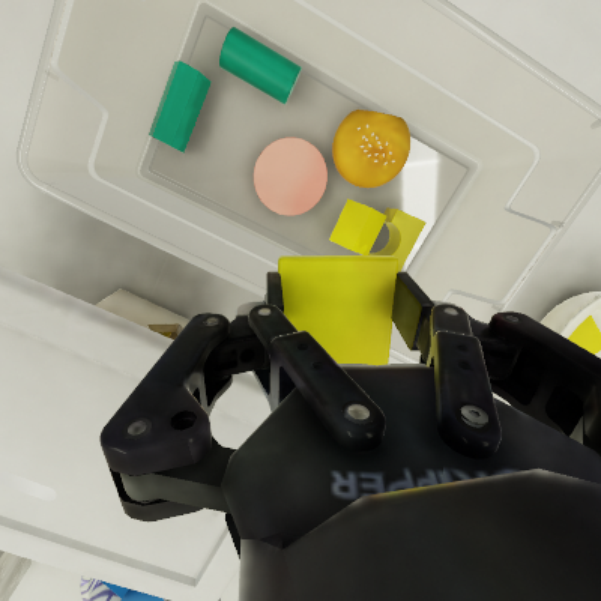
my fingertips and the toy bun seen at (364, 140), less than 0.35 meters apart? Yes.
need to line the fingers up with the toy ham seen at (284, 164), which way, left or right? Looks like left.
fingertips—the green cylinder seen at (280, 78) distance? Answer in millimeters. 193 millimeters.
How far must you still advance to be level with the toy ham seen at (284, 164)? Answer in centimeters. 16.8 centimeters more.
